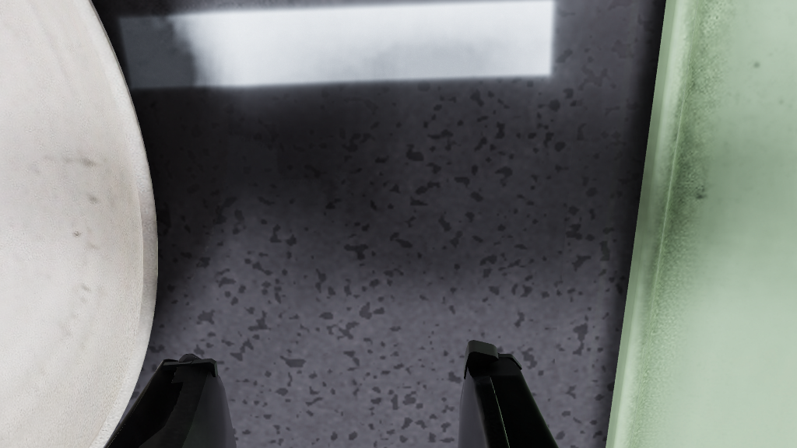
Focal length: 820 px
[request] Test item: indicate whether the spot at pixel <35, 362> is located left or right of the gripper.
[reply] The spot at pixel <35, 362>? left.
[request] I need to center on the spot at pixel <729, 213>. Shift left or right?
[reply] Going by the photo, right.
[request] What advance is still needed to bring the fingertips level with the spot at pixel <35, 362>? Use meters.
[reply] 0.049 m from the fingertips.
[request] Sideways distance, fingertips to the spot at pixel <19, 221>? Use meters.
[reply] That's 0.071 m left.
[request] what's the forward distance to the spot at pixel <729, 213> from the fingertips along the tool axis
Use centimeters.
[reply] The spot at pixel <729, 213>: 6.1 cm.
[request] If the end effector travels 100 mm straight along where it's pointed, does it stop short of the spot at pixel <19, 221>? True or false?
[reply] false
